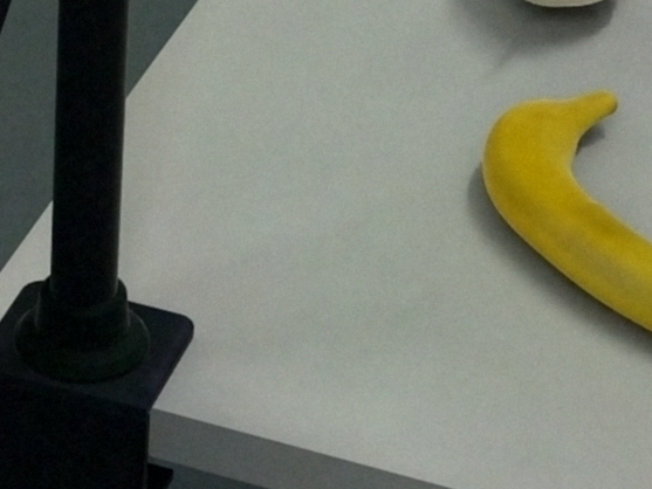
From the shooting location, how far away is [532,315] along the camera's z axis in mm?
1401

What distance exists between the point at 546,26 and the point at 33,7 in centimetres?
146.9

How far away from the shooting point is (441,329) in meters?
1.388

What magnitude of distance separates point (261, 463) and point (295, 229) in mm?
146

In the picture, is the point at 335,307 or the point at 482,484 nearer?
the point at 482,484

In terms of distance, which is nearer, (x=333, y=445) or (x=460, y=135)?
(x=333, y=445)

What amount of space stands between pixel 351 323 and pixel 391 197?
0.317ft

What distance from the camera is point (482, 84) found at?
1.546 meters

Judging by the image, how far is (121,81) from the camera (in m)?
1.271

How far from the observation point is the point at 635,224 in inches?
57.54

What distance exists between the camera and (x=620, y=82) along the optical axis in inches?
61.26

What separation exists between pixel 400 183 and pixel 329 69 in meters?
0.095

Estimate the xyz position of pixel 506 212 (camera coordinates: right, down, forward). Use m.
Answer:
(0.077, -0.014, 1.435)

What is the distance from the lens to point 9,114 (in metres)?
2.865

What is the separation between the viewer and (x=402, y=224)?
144.9 centimetres

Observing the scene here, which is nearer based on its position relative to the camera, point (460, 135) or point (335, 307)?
point (335, 307)

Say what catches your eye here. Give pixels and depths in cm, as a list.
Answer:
- yellow banana (540, 162): 143.7 cm
- black pole mount (123, 353): 133.5 cm

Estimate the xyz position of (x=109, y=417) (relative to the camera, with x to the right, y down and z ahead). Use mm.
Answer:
(-86, 69, 1327)
